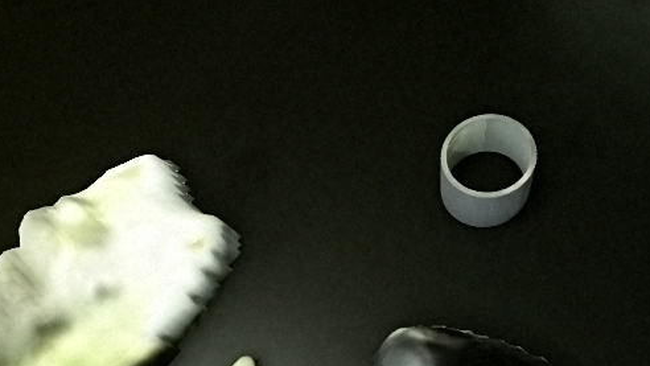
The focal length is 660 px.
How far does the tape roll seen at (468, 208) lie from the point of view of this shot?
About 57.1cm
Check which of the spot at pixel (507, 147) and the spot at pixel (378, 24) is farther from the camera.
The spot at pixel (378, 24)
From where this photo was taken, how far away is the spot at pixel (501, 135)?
About 60.6cm
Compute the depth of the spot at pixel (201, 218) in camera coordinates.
About 60.1cm
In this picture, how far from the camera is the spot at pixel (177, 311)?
About 57.4cm
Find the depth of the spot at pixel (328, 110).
About 69.9cm
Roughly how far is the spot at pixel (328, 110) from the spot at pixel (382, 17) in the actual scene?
About 14.2cm
